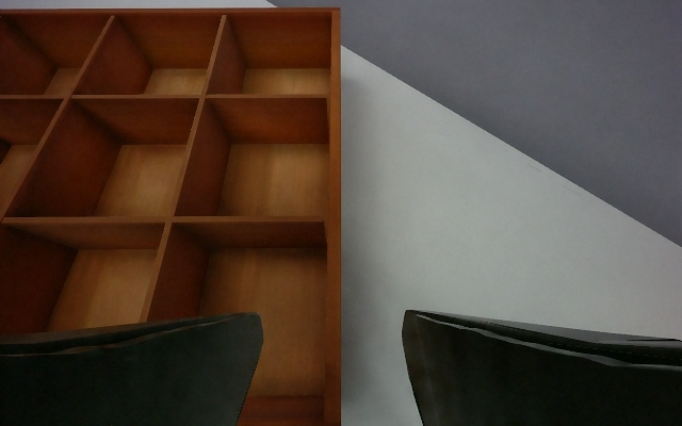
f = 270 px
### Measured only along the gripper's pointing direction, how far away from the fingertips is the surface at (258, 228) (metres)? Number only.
0.063

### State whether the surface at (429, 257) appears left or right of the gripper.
right

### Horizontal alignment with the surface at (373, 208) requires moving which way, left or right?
right

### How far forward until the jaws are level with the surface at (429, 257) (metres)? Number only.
0.092

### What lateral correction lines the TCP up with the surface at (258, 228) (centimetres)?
left: 4.1

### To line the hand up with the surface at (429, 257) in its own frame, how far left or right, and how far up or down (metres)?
right: 0.063, down: 0.047

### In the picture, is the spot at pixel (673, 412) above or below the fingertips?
below

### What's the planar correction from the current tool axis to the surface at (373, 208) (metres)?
right: 0.027, down: 0.023

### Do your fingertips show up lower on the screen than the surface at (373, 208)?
yes

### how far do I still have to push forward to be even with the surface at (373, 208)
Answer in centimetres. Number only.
12.0

